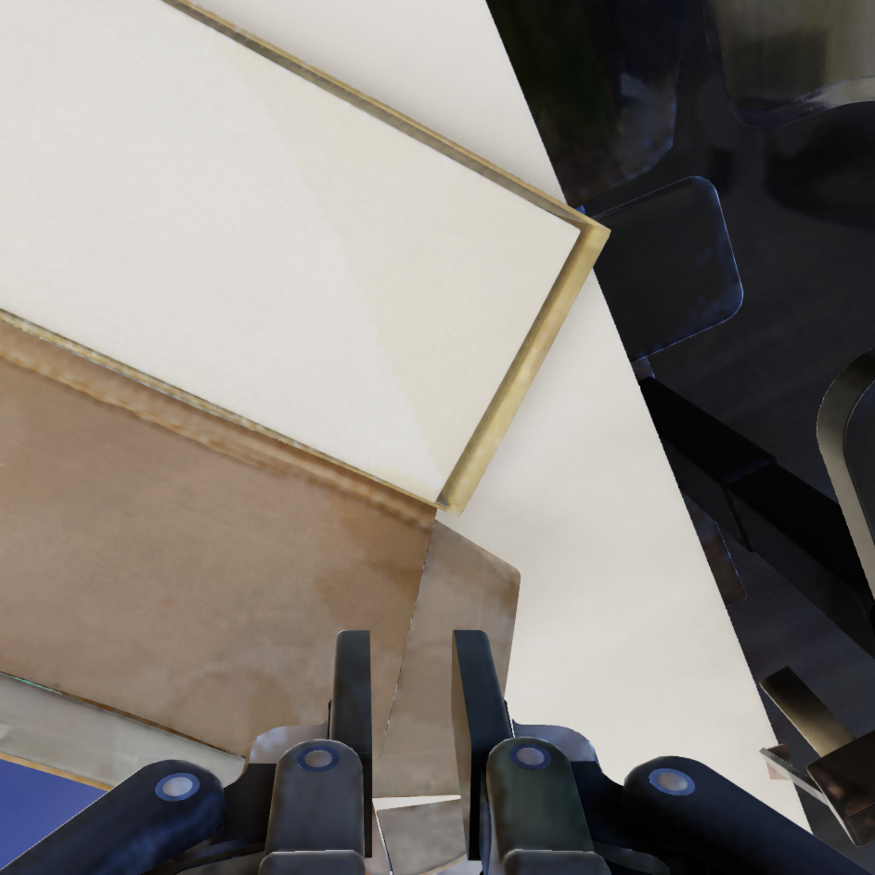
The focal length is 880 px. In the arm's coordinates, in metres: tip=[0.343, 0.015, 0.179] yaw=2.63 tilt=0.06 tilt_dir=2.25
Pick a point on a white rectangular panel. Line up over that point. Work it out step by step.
White rectangular panel: pixel (19, 90)
Where the gripper would land: (368, 416)
Offset right in the image ≈ -0.114 m
Offset up in the image ≈ 0.113 m
Image right, in the arm's axes = (cos(yaw), sin(yaw)) = (cos(2.63), sin(2.63)) = (-0.872, 0.490)
Image up, in the arm's axes = (-sin(yaw), cos(yaw)) = (-0.490, -0.872)
Move = offset right × image right + offset up × image up = -0.114 × (-0.872, 0.490) + 0.113 × (-0.490, -0.872) = (0.044, -0.154) m
Target = tip + move = (0.343, 0.015) + (0.044, -0.154) = (0.387, -0.139) m
Distance to move = √(0.044² + (-0.154)²) = 0.160 m
Lined up before moving (within 0.02 m)? 0.160 ≥ 0.02, so no
